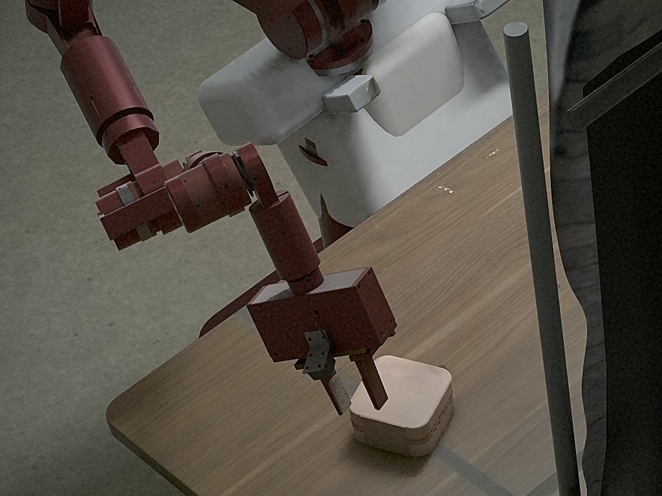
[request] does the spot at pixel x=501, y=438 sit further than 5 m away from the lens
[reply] No.
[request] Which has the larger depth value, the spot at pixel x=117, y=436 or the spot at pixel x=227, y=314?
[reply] My answer is the spot at pixel x=227, y=314.
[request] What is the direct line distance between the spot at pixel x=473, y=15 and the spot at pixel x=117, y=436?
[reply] The distance is about 0.88 m.
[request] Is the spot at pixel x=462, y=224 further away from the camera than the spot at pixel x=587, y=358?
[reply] Yes.
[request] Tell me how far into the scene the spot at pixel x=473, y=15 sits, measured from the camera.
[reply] The camera is 3.14 m from the spot at pixel x=473, y=15.
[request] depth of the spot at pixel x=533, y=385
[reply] Roughly 2.57 m.
